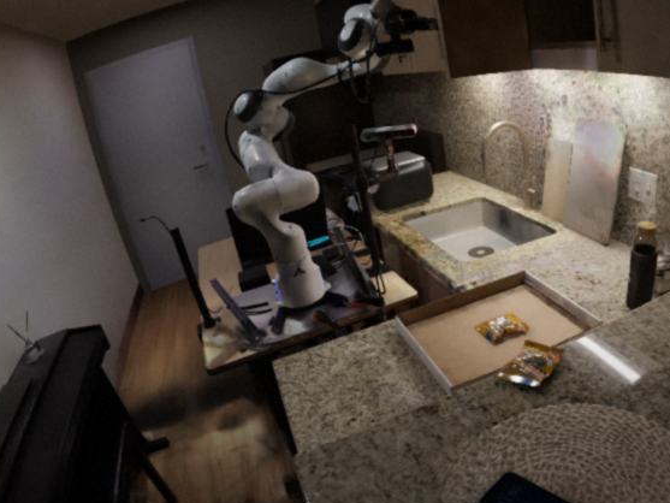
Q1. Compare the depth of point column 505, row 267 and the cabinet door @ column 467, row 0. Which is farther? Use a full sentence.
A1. Between the cabinet door @ column 467, row 0 and point column 505, row 267, the one that lies farther from the camera is point column 505, row 267.

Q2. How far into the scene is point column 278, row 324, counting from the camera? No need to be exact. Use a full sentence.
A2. Measured from the camera, point column 278, row 324 is 1.4 metres away.

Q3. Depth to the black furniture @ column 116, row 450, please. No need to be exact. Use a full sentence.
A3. The black furniture @ column 116, row 450 sits 1.5 metres from the camera.

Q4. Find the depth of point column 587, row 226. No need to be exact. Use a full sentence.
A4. The range from the camera to point column 587, row 226 is 1.4 metres.

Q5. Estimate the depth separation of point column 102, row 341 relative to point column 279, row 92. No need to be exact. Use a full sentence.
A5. Relative to point column 279, row 92, point column 102, row 341 is further back by 0.5 metres.

